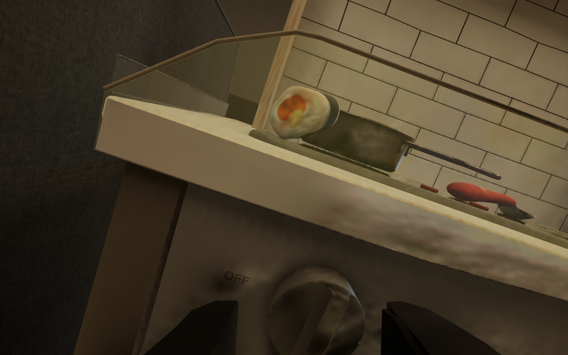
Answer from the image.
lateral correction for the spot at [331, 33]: Right.
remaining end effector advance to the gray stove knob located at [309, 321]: 13 mm.
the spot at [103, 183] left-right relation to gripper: Left.
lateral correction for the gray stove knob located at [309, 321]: 2 mm right.
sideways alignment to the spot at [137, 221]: 68 mm left.
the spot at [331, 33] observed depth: 359 mm.
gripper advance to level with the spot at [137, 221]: 25 mm.
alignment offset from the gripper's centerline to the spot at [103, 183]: 247 mm left, 18 mm up.
